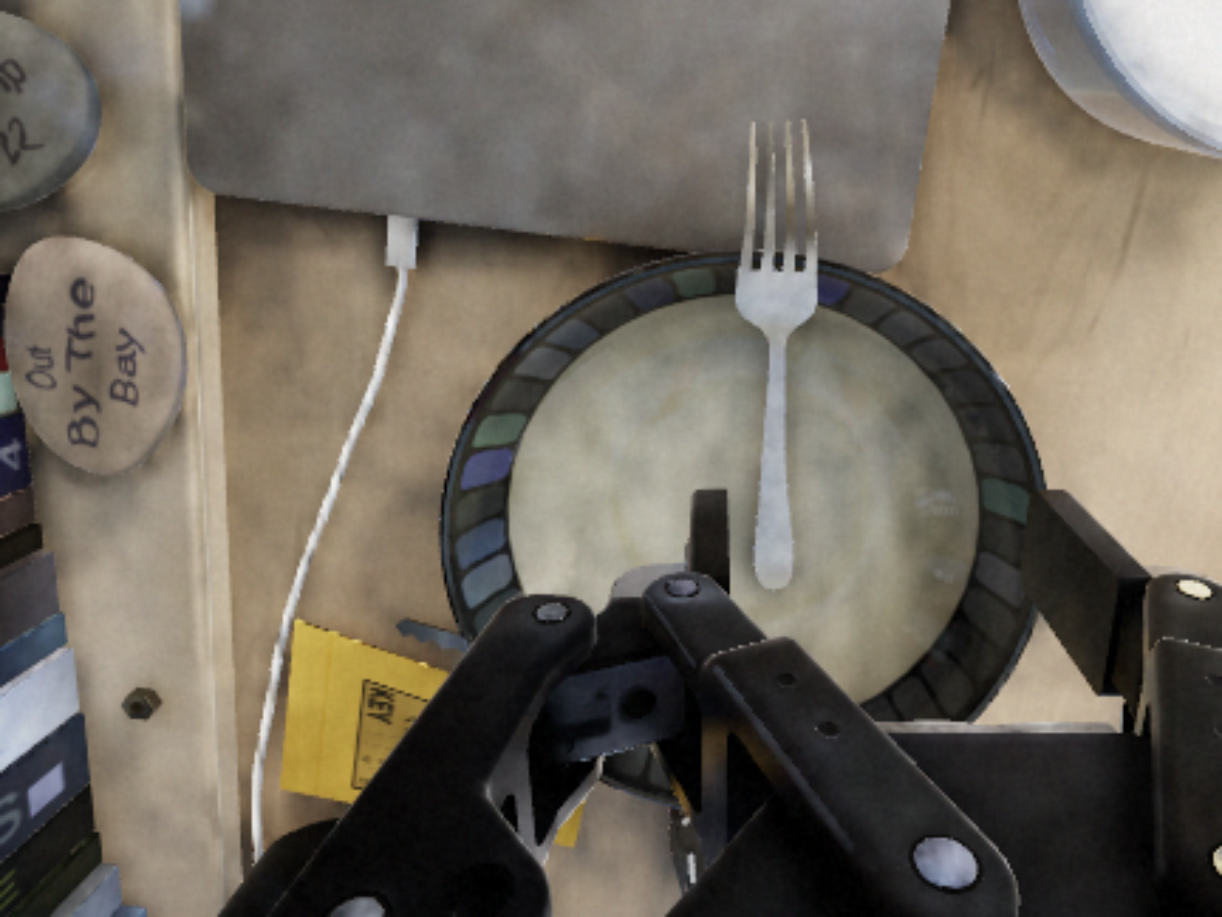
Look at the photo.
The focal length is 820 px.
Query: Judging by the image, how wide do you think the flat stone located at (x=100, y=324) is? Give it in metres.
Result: roughly 0.065 metres
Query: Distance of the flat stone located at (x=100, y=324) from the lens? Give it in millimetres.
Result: It's roughly 291 millimetres from the lens.
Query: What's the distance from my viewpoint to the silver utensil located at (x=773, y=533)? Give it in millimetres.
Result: Roughly 309 millimetres.
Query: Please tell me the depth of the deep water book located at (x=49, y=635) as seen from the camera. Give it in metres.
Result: About 0.329 metres from the camera.
